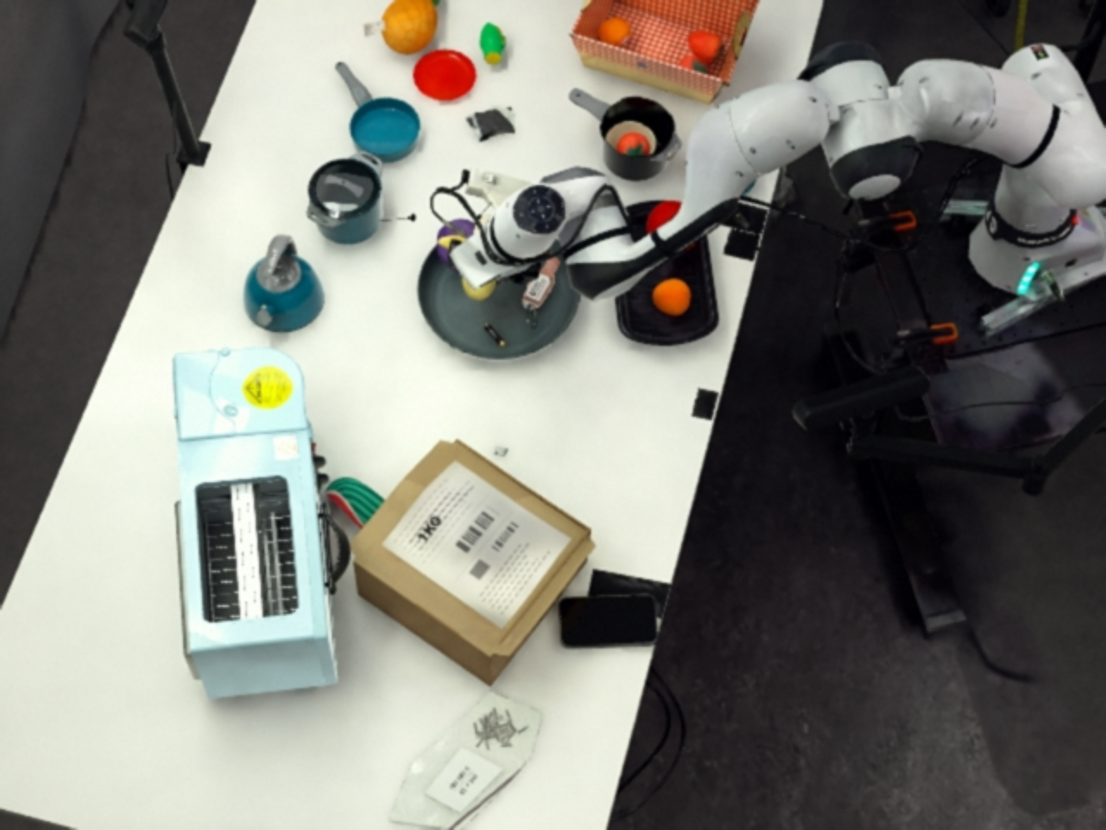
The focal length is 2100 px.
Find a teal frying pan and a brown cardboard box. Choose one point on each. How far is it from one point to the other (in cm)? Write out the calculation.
Teal frying pan: at (374, 135), depth ≈ 337.2 cm
Brown cardboard box: at (479, 583), depth ≈ 289.2 cm
Gap in the image plane ≈ 70.5 cm
Depth gap = 337.2 - 289.2 = 48.0 cm
Distance = sqrt(gap in the image plane^2 + depth gap^2) = sqrt(70.5^2 + 48.0^2) = 85.3 cm
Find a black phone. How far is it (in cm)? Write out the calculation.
Pixel: (584, 616)
Edges: (558, 623), (656, 619)
Size in the image = sqrt((656 - 558)^2 + (623 - 619)^2) = 98 px
True size ≈ 13.9 cm
Depth = focal length * true size / size in the image = 2100 * 13.9 / 98 = 297.9 cm
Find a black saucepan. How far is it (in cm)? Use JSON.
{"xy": [655, 114], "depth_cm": 333.3}
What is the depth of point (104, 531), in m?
3.048
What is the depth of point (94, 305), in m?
4.112
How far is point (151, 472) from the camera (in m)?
3.092
